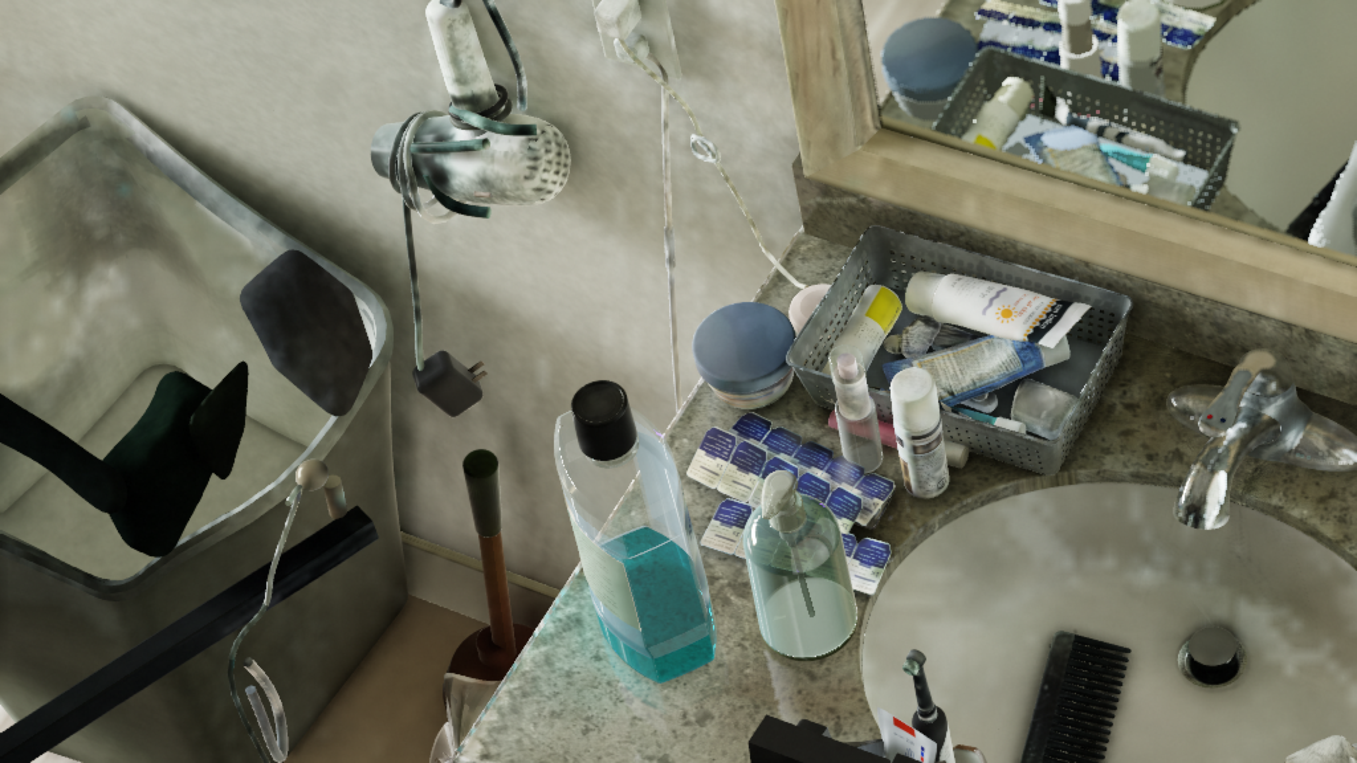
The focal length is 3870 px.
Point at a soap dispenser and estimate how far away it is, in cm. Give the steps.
Position in the image: (811, 588)
Edges: (748, 575), (845, 555)
Apparent span = sqrt((845 - 748)**2 + (575 - 555)**2) = 99 px
Real span ~ 7.2 cm
Distance from the camera = focal length * real span / apparent span = 3870 * 7.2 / 99 = 281.5 cm
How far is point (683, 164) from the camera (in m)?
3.173
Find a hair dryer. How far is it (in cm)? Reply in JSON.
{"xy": [472, 150], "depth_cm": 317.2}
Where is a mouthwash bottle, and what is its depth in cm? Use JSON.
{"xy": [664, 627], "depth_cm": 283.7}
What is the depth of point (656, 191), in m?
3.223
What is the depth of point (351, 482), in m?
3.606
